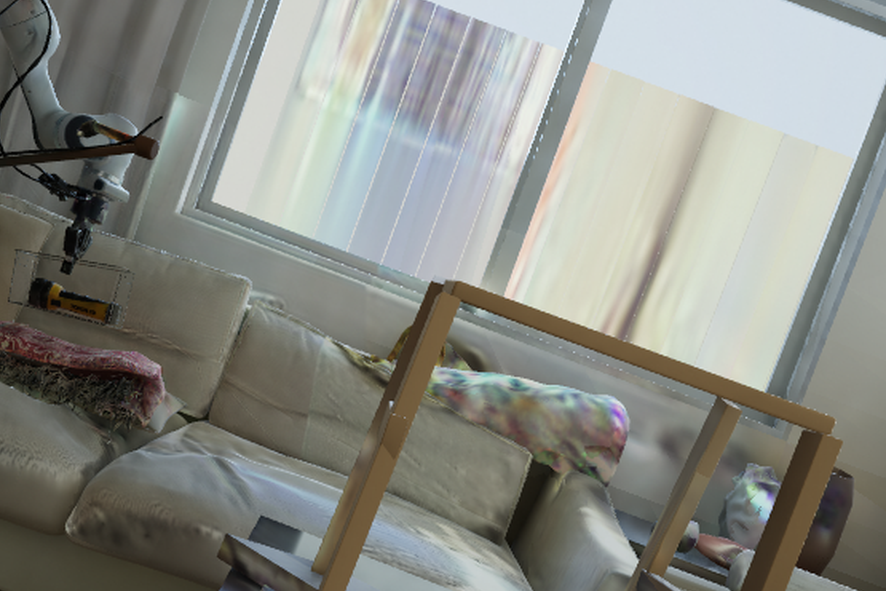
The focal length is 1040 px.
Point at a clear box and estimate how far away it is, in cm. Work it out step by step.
Pixel: (102, 291)
Edges: (13, 276), (128, 299)
Apparent size = √((128 − 13)² + (299 − 276)²) = 117 px
Real size ≈ 25.3 cm
Depth = focal length × real size ÷ apparent size = 1040 × 25.3 ÷ 117 = 224.9 cm
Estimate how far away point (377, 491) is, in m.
1.03
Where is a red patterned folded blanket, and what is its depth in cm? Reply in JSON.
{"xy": [85, 369], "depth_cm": 221.5}
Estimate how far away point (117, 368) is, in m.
2.17
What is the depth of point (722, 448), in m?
1.31
